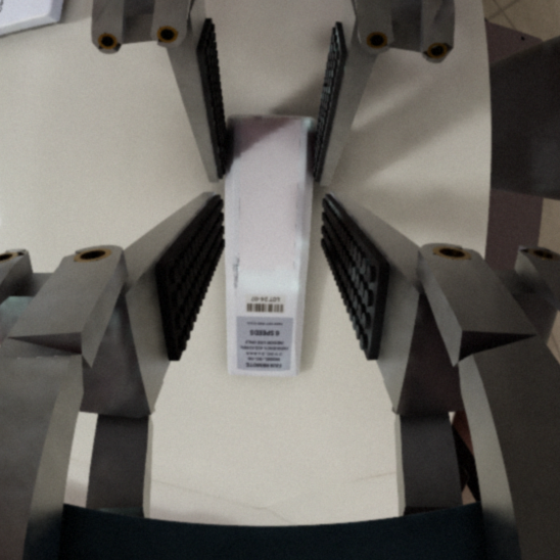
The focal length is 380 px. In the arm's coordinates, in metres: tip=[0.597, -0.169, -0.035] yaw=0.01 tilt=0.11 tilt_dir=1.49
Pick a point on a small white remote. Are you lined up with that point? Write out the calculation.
Small white remote: at (266, 295)
Going straight down, the gripper lands at: (272, 211)
Error right in the image ≈ -0.002 m
Error up in the image ≈ -0.042 m
Image right, in the arm's axes = (cos(yaw), sin(yaw)) = (cos(0.01), sin(0.01)) = (1.000, 0.010)
Image up, in the arm's axes = (-sin(yaw), cos(yaw)) = (-0.010, 1.000)
Move = error right · image right + error up · image up = -0.002 · (1.000, 0.010) + (-0.042) · (-0.010, 1.000) = (-0.002, -0.042) m
New position = tip + move = (0.597, -0.169) + (-0.002, -0.042) = (0.595, -0.211) m
Length of the move = √((-0.002)² + (-0.042)²) = 0.042 m
Lined up (within 0.02 m)? 0.042 ≥ 0.02, so no
